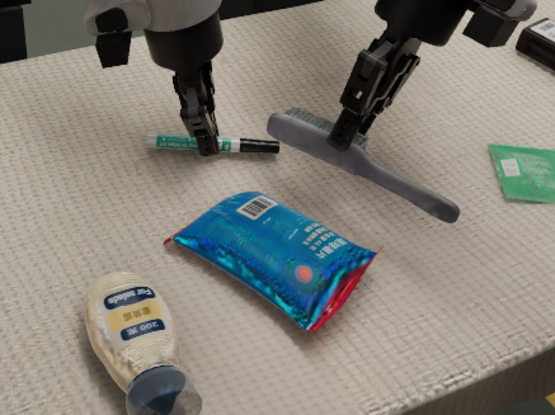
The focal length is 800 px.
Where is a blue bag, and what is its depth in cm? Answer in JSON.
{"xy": [273, 268], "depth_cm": 73.1}
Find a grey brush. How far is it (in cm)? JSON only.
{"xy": [288, 131], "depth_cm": 80.8}
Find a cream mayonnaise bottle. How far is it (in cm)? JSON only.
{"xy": [125, 321], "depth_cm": 66.6}
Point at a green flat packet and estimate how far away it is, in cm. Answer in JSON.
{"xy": [548, 175], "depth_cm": 89.7}
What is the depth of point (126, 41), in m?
0.77
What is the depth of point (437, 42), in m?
0.72
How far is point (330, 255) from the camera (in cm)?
74.5
